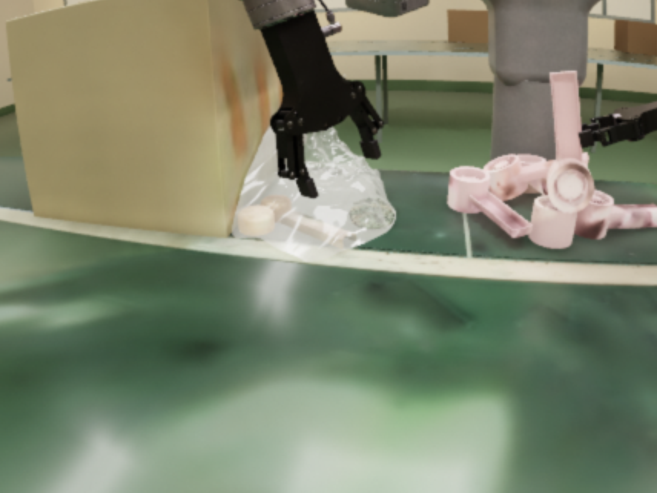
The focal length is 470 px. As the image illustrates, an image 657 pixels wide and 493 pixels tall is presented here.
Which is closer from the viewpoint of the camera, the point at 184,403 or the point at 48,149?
the point at 184,403

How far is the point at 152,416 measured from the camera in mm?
338

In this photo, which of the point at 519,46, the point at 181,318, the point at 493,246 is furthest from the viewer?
the point at 519,46

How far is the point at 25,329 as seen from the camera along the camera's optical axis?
41.7cm

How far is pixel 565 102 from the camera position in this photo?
1.665ft

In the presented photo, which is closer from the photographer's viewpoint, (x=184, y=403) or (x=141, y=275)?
(x=184, y=403)

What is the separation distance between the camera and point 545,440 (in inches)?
12.37

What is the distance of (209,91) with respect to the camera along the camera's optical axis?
52.5 centimetres

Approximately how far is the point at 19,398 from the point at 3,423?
0.032 meters

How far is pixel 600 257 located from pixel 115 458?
56.5 centimetres

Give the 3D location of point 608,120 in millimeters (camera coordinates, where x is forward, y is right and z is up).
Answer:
(516, 367, 142)

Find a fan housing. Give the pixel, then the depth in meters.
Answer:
(565, 178), 0.528 meters

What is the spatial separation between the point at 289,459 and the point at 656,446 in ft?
0.936

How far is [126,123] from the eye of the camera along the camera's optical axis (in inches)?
22.18

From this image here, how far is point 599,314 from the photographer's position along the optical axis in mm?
440

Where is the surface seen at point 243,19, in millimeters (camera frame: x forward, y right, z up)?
(590, -112, 317)

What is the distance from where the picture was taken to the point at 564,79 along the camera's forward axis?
0.497 m

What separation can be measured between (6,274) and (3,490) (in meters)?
0.356
